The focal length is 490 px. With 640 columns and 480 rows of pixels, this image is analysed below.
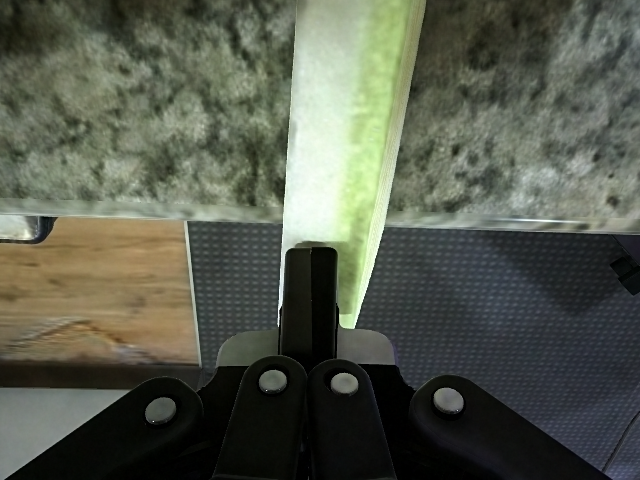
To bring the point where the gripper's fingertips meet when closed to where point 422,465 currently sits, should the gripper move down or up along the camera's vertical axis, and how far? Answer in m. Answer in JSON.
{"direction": "down", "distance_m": 0.028}

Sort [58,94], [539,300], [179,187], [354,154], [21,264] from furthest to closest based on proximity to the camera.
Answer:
[539,300] → [21,264] → [179,187] → [58,94] → [354,154]

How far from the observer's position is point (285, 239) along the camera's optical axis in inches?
4.95

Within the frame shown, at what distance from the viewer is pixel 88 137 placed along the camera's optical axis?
0.574ft

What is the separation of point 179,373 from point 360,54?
5.417 ft

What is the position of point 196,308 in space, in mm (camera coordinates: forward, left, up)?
(1492, 374, -208)

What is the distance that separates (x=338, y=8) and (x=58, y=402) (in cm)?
169.7

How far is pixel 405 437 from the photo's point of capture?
8.3cm

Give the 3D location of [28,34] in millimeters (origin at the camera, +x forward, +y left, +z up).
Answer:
(156, 92, 65)

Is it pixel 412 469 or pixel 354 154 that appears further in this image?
pixel 354 154

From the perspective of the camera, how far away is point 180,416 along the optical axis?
0.08m

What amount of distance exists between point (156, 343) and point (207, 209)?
1496 millimetres

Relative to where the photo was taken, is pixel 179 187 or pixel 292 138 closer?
pixel 292 138

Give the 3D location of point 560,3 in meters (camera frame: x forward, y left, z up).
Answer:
(0.154, -0.075, 0.074)

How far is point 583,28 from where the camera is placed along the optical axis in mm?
159

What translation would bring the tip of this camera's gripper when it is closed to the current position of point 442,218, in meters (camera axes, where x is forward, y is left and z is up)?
(0.066, -0.051, 0.018)

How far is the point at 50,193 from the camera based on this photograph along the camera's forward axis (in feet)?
0.61

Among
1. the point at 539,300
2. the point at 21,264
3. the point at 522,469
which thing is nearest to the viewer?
the point at 522,469

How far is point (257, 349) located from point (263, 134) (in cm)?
9.7

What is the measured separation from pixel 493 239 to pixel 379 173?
1.35m

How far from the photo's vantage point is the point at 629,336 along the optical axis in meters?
1.60

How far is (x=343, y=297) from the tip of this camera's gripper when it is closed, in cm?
1.0

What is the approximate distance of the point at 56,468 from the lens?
73 millimetres

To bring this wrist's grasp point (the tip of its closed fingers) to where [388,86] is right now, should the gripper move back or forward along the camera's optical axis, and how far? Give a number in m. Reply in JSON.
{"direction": "back", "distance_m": 0.032}

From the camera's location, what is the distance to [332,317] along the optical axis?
10.3 centimetres

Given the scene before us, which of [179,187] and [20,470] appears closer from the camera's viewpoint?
[20,470]

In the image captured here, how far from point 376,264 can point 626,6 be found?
127.1 centimetres
